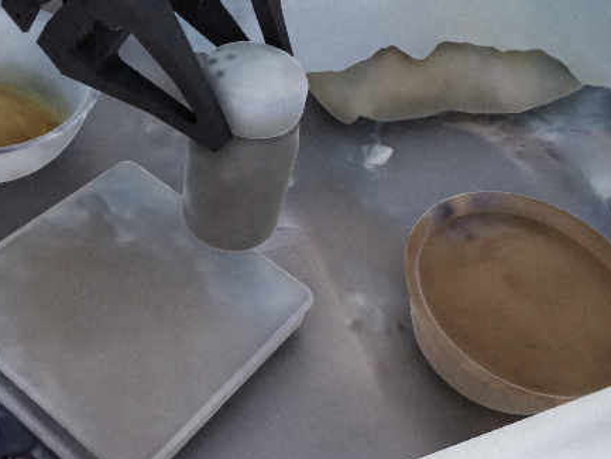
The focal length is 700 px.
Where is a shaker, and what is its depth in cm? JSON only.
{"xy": [246, 202], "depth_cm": 32.6}
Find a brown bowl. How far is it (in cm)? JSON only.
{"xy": [491, 390], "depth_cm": 37.9}
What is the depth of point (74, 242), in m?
0.39
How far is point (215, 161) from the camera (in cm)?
31.0
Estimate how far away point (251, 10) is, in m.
0.48
